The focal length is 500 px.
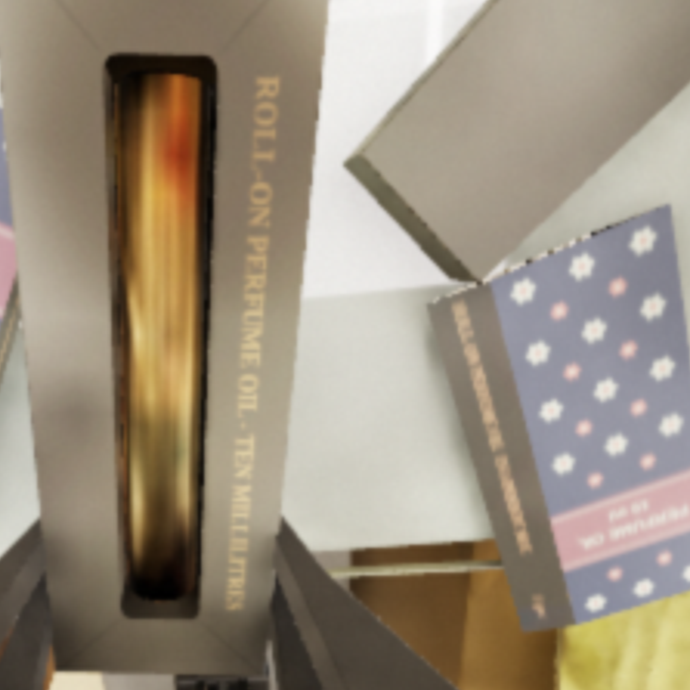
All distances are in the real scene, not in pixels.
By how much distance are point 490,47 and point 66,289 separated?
0.143 meters

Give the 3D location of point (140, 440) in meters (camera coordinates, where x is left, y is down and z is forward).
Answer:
(0.047, 0.022, 0.103)

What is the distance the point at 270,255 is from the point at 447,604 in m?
0.611

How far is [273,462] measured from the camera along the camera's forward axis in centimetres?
11.2

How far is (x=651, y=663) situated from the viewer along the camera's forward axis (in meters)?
0.451

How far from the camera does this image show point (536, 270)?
8.38 inches

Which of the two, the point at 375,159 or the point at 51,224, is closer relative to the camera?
the point at 51,224

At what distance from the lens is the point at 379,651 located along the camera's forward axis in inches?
3.21

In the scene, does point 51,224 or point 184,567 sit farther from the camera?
point 184,567

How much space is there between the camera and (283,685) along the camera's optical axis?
0.107 m

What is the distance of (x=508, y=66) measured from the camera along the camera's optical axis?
0.597ft

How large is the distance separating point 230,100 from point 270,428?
64mm

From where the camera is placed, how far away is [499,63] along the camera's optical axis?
0.181 meters

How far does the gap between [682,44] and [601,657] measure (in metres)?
0.460

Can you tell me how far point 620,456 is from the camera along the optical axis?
0.782 feet

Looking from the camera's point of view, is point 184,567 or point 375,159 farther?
point 375,159

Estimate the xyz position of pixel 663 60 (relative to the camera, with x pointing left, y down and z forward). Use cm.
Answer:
(-7.9, -7.5, 19.5)
